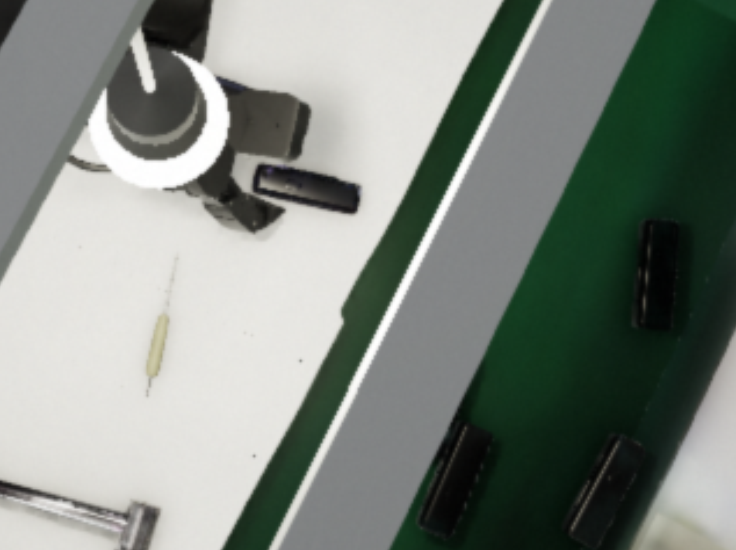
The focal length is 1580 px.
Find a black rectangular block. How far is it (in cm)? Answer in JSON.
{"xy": [609, 497], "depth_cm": 133.3}
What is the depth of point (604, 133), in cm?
140.9
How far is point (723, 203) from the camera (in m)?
1.41
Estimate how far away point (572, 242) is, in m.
1.39
